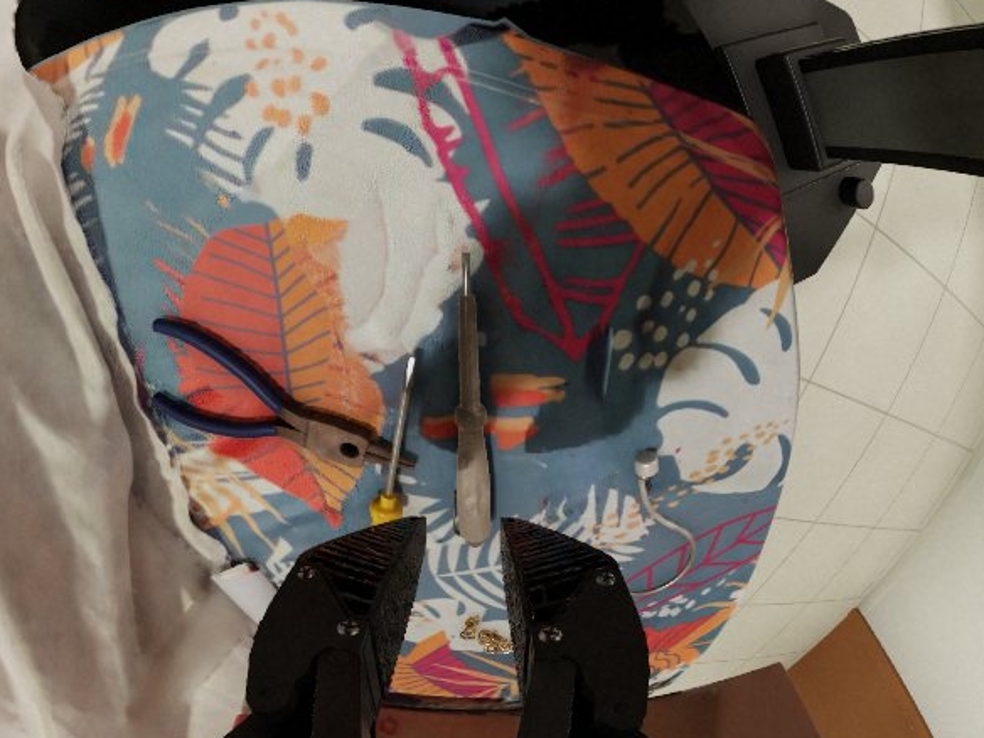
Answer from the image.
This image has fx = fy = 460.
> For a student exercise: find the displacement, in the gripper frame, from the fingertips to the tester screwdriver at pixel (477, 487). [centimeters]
Right 0.5 centimetres, then up 0.2 centimetres, then forward 3.0 centimetres.
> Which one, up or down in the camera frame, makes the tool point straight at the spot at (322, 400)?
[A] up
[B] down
A
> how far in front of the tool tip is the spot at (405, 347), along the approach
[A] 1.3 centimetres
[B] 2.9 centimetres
B
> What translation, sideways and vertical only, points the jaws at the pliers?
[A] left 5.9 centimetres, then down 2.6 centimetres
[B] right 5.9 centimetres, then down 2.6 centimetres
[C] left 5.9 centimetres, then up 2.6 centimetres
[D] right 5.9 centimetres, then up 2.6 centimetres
C
